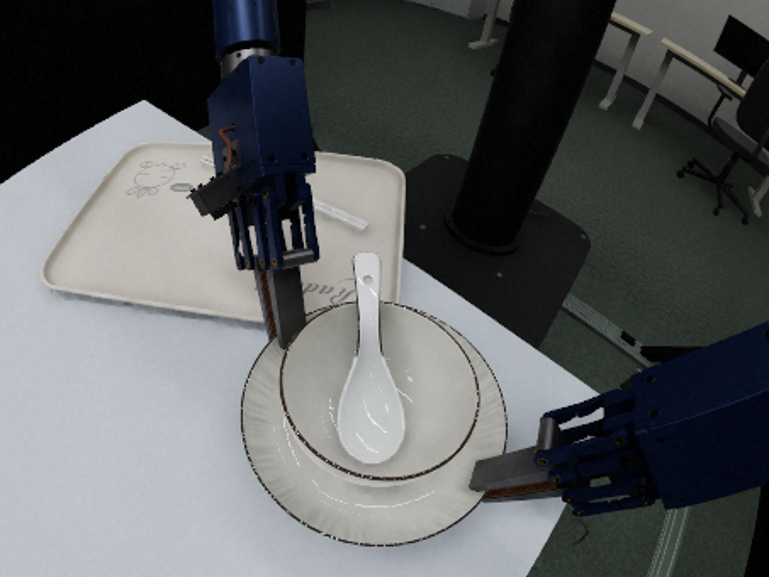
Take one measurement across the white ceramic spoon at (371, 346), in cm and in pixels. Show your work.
Actual span ≈ 13.4 cm
Edges: (371, 253), (371, 463)
Span in the image = 463 - 253 = 210 px
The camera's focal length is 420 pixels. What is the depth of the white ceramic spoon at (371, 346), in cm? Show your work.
Depth = focal length * actual span / span in the image = 420 * 13.4 / 210 = 26.8 cm
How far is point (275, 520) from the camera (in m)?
0.26
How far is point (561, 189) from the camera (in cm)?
176.6
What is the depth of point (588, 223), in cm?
163.6
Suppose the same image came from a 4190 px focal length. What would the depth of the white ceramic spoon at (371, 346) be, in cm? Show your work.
Depth = focal length * actual span / span in the image = 4190 * 13.4 / 210 = 267.4 cm
